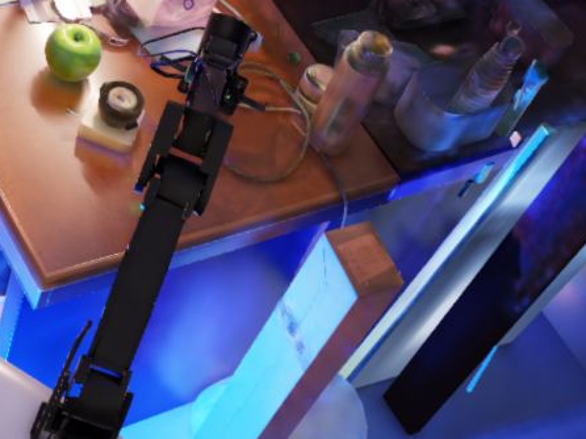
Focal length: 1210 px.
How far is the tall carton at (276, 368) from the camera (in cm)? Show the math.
Real size: about 13.9 cm
Opposite edges: (249, 348), (317, 399)
Size in pixels = sqrt((317 - 249)^2 + (399 - 348)^2) = 85 px
Distance = focal length * real size / size in pixels = 1210 * 13.9 / 85 = 197.9 cm
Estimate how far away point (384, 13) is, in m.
2.15
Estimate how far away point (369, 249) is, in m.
1.77
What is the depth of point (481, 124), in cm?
199.0
